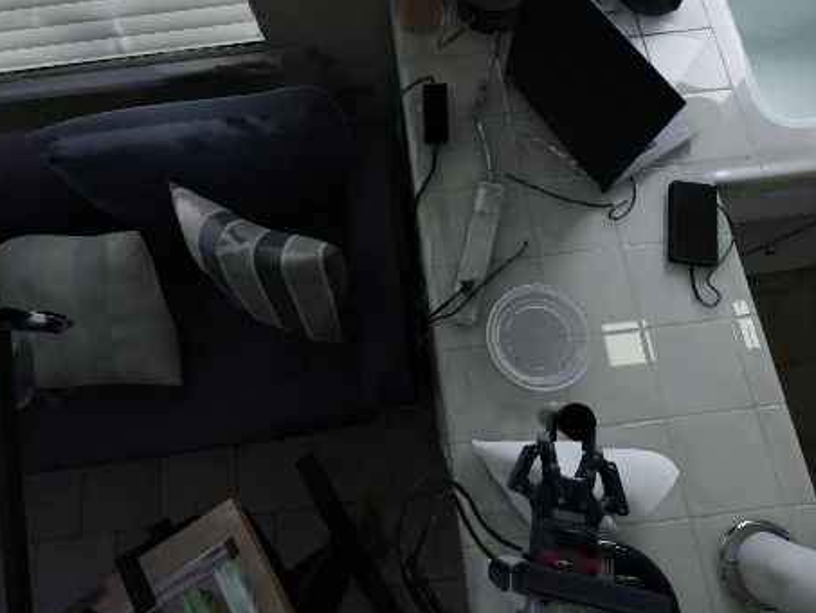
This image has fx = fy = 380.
Q1. What does the clear plastic plate located at (555, 354) measure across? In centimeters, please. A rough figure will do. Format: JSON
A1. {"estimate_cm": 19}

Q2. Compare the black laptop located at (618, 132) with the light grey pillow located at (121, 265): which one is closer to the camera? Format: JSON
A2. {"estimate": "black laptop"}

Q3. Could you work out the distance between the light grey pillow located at (121, 265) and the black laptop located at (618, 132)? In centimeters, please. A rough figure will do. Format: JSON
A3. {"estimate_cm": 117}

